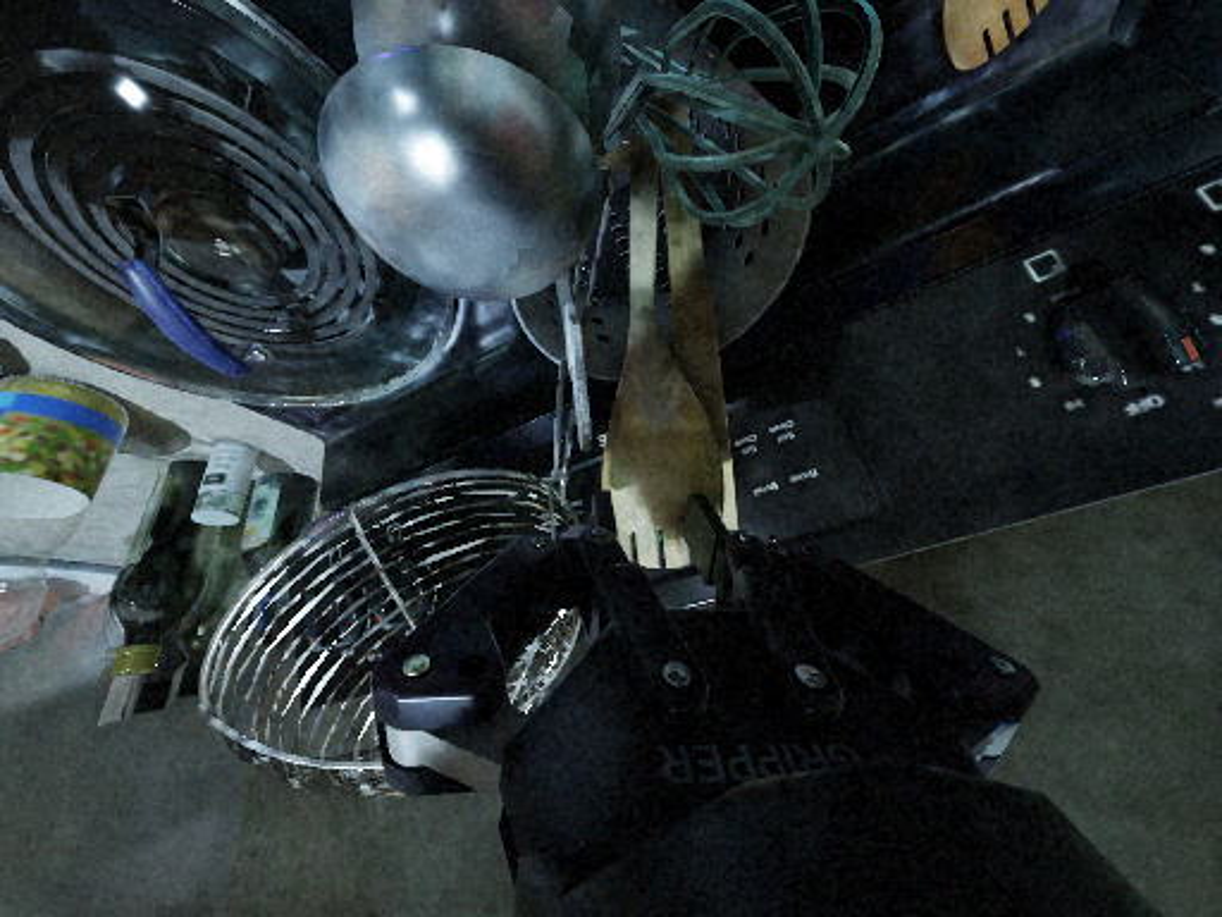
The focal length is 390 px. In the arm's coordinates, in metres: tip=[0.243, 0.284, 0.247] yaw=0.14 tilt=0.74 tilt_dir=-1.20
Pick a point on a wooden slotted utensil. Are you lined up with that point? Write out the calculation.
Wooden slotted utensil: pixel (650, 469)
Where the gripper would land if lowered straight down: (563, 197)
Offset right in the image ≈ 0.008 m
Offset up in the image ≈ -0.003 m
Image right, in the arm's axes = (cos(yaw), sin(yaw)) = (cos(0.14), sin(0.14)) = (0.990, 0.140)
Image up, in the arm's axes = (-sin(yaw), cos(yaw)) = (-0.140, 0.990)
Move = offset right × image right + offset up × image up = 0.008 × (0.990, 0.140) + (-0.003) × (-0.140, 0.990) = (0.008, -0.002) m
Target = tip + move = (0.243, 0.284) + (0.008, -0.002) = (0.251, 0.282) m
Distance to move = √(0.008² + (-0.002)²) = 0.008 m
Lined up (within 0.02 m)? 0.008 < 0.02, so yes
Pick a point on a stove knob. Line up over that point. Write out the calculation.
Stove knob: pixel (1096, 328)
Where the gripper would land if lowered straight down: (563, 197)
Offset right in the image ≈ 0.230 m
Offset up in the image ≈ 0.051 m (measured parallel to the ground, though from here the point appears below the landing spot)
Image right, in the arm's axes = (cos(yaw), sin(yaw)) = (cos(0.14), sin(0.14)) = (0.990, 0.140)
Image up, in the arm's axes = (-sin(yaw), cos(yaw)) = (-0.140, 0.990)
Move = offset right × image right + offset up × image up = 0.230 × (0.990, 0.140) + 0.051 × (-0.140, 0.990) = (0.221, 0.083) m
Target = tip + move = (0.243, 0.284) + (0.221, 0.083) = (0.464, 0.367) m
Distance to move = √(0.221² + 0.083²) = 0.236 m
Lined up before moving (within 0.02 m)? 0.236 ≥ 0.02, so no
